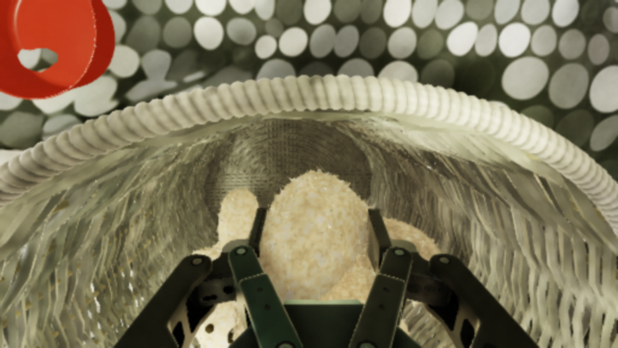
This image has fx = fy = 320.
* **the spot at (404,216) range from camera (millimeters):** 300
* **the spot at (269,266) depth (millimeters):** 149
* **the spot at (430,251) depth value (millimeters):** 207
* **camera depth of the spot at (547,334) (millimeters):** 162
